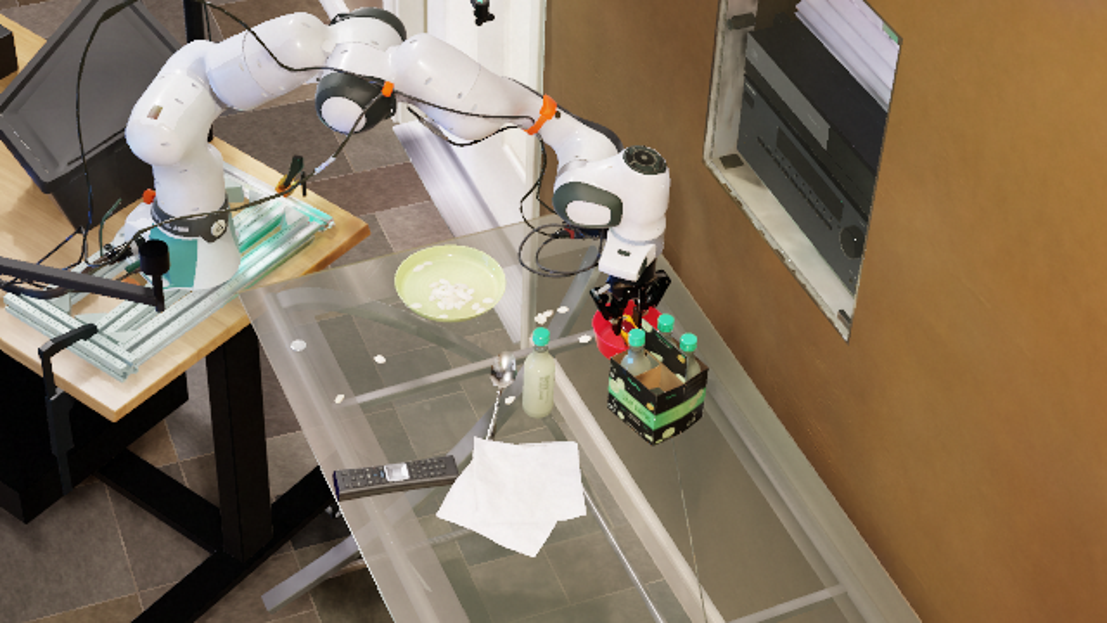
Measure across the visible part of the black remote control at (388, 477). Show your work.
Actual size ≈ 18.9 cm
Edges: (333, 486), (456, 468)
Size in the image = √((456 − 333)² + (486 − 468)²) = 124 px
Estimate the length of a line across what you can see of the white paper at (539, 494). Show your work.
Actual size ≈ 19.2 cm
Edges: (470, 463), (584, 514)
Size in the image = √((584 − 470)² + (514 − 463)²) = 125 px
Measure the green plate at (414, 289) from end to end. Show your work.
Actual size ≈ 18.5 cm
Edges: (394, 283), (504, 283)
Size in the image = 504 − 394 = 110 px
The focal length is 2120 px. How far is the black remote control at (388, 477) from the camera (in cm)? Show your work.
Distance = focal length × actual size / size in the image = 2120 × 18.9 / 124 = 323.1 cm
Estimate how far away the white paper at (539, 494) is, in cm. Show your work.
Distance = focal length × actual size / size in the image = 2120 × 19.2 / 125 = 325.6 cm
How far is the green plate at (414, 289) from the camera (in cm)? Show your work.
Distance = focal length × actual size / size in the image = 2120 × 18.5 / 110 = 356.5 cm
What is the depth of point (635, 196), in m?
3.239
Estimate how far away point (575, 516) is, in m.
3.203
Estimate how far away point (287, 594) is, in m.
4.010
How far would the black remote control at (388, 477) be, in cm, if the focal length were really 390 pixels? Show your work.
Distance = focal length × actual size / size in the image = 390 × 18.9 / 124 = 59.4 cm
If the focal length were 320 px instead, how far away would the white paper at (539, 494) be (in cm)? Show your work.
Distance = focal length × actual size / size in the image = 320 × 19.2 / 125 = 49.2 cm
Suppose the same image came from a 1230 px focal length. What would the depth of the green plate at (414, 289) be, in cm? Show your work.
Distance = focal length × actual size / size in the image = 1230 × 18.5 / 110 = 206.9 cm
